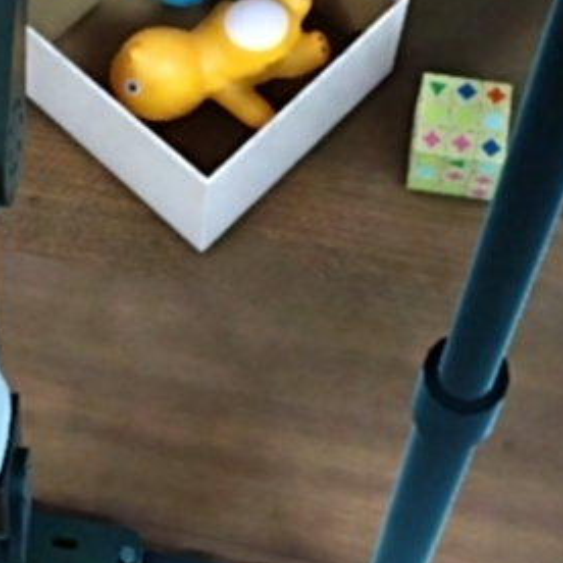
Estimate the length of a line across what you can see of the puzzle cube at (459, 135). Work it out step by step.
Actual size ≈ 7.5 cm
Opposite edges: (451, 193), (467, 79)
Size in pixels = √((467 - 451)² + (193 - 79)²) = 115 px
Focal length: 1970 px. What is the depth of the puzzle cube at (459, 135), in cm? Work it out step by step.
Distance from the camera = focal length · actual size / size in pixels = 1970 · 7.5 / 115 = 128.5 cm
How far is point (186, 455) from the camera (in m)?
1.196
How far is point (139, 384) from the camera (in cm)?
121.7
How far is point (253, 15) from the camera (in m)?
1.245
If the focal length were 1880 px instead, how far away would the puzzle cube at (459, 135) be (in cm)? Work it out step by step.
Distance from the camera = focal length · actual size / size in pixels = 1880 · 7.5 / 115 = 122.6 cm
